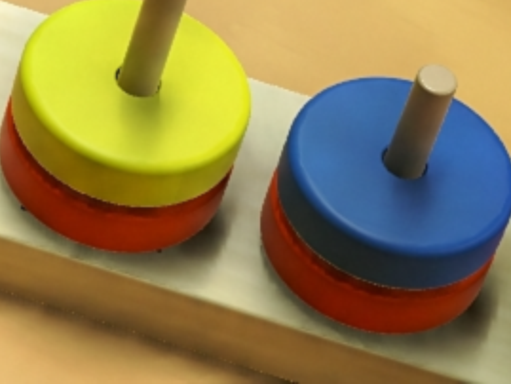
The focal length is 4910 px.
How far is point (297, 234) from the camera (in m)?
0.725
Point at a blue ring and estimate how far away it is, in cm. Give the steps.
Position in the image: (409, 229)
Edge pixels: (286, 139), (504, 228)
Size in pixels = √((504 − 286)² + (228 − 139)²) = 235 px
Real size ≈ 3.4 cm
Distance = focal length × real size / size in pixels = 4910 × 3.4 / 235 = 71.0 cm
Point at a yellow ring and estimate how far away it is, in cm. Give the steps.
Position in the image: (211, 124)
Edge pixels: (17, 66), (243, 139)
Size in pixels = √((243 − 17)² + (139 − 66)²) = 237 px
Real size ≈ 3.5 cm
Distance = focal length × real size / size in pixels = 4910 × 3.5 / 237 = 72.5 cm
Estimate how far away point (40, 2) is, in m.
0.780
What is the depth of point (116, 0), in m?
0.737
